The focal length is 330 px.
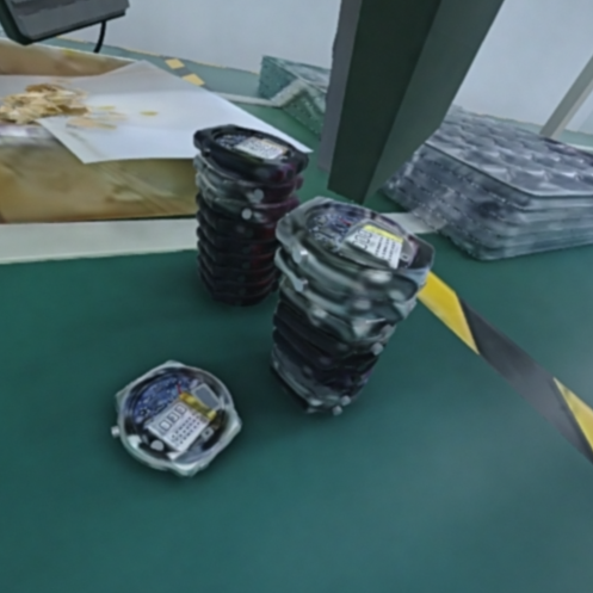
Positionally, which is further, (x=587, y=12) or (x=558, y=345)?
(x=587, y=12)

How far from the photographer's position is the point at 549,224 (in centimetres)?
35.5

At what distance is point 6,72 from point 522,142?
0.67 metres

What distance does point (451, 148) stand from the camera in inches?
15.16

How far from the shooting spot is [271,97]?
0.68 metres

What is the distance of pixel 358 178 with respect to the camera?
3.6cm

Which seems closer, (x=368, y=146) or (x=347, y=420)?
(x=368, y=146)

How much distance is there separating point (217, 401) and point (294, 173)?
103mm

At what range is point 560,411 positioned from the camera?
0.646ft

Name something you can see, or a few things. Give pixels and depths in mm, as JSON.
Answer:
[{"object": "silver housing", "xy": [166, 417], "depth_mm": 120}]

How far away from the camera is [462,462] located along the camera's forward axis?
152mm

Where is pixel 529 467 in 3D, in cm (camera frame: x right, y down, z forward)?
(11.1, 8.3, 16.0)

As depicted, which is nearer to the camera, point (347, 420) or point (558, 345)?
point (347, 420)

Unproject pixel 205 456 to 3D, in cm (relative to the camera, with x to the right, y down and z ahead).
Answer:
(-3.4, 5.9, 11.3)

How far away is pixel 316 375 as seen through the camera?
0.403 ft

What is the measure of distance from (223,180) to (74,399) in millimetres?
110

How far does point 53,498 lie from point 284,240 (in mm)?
115

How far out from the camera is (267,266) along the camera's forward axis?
181 millimetres
